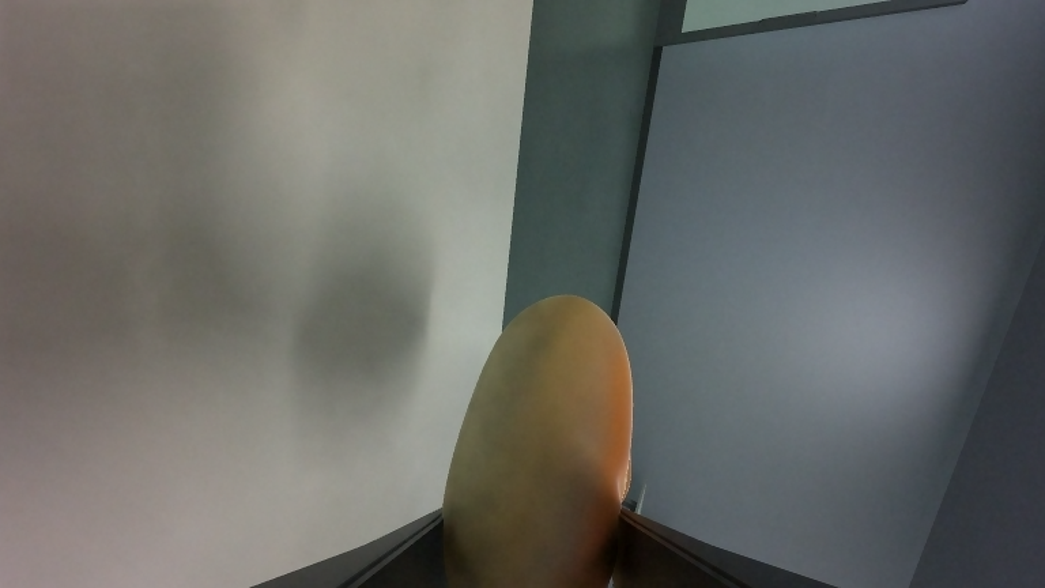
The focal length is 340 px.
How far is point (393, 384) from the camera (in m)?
0.21
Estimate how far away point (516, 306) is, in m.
1.93
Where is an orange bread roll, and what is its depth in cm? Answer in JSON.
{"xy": [534, 466], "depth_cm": 6.4}
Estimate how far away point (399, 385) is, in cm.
21.4
